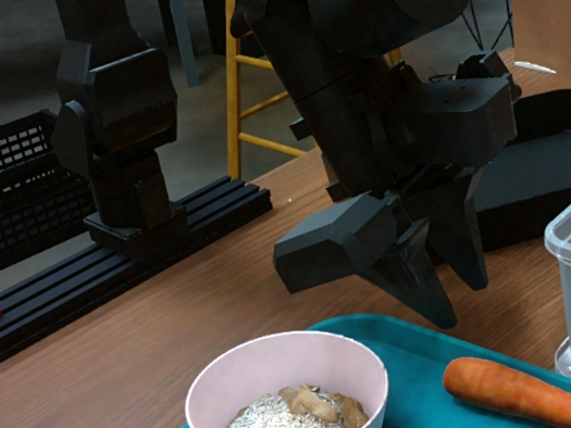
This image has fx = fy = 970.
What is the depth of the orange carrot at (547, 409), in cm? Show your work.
Actual size: about 2.3 cm
Edge pixels: (543, 423), (555, 387)
Size in the image = sqrt((555 - 543)^2 + (423 - 387)^2) = 38 px
Depth = focal length * actual size / size in the image = 970 * 2.3 / 38 = 58.7 cm
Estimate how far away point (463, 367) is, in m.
0.601
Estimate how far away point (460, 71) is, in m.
0.530
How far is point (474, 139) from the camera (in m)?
0.491
